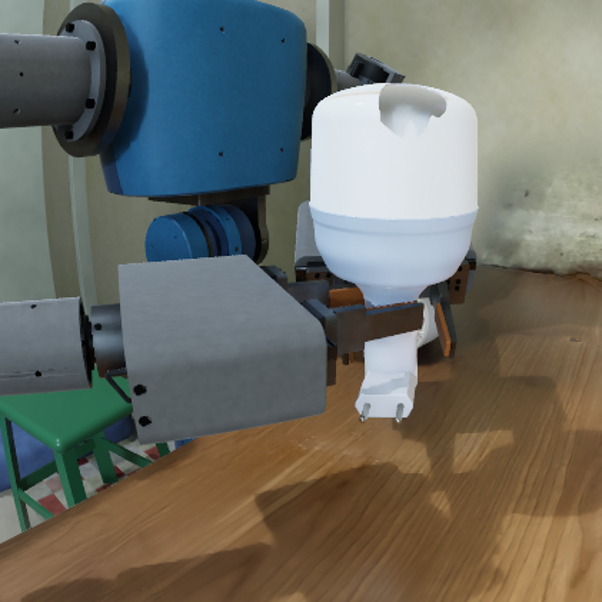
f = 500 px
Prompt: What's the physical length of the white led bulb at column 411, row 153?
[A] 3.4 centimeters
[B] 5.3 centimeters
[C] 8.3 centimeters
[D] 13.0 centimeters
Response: D

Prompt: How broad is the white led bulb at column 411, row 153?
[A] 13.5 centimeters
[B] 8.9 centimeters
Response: B

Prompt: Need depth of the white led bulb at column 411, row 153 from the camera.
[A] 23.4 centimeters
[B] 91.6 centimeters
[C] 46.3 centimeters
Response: A

